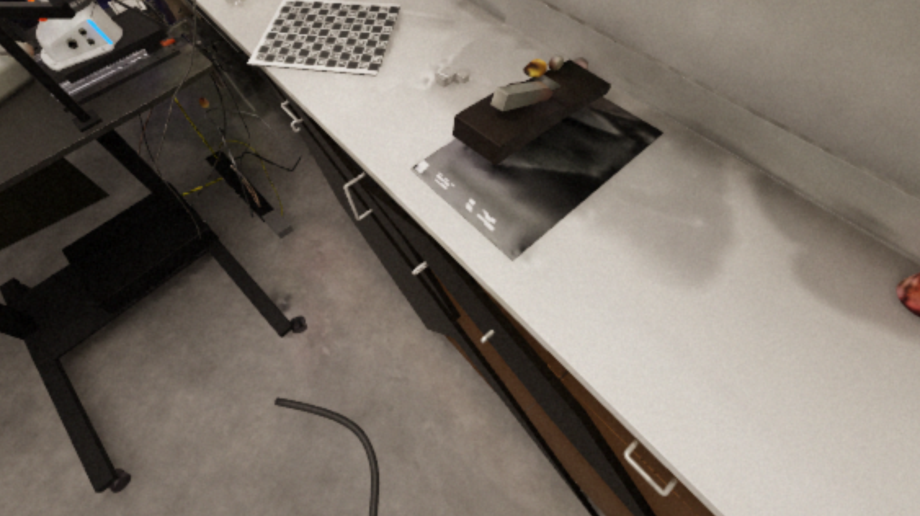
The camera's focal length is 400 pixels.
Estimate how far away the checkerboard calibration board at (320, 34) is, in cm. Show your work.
Actual size ≈ 36.9 cm
Endpoints: (266, 30), (388, 40)
Size in the image = √((388 - 266)² + (40 - 30)²) = 122 px
Distance = focal length · actual size / size in the image = 400 · 36.9 / 122 = 121.0 cm
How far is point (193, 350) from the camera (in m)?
1.596
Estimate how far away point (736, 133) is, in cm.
85.3
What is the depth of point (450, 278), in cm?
92.0
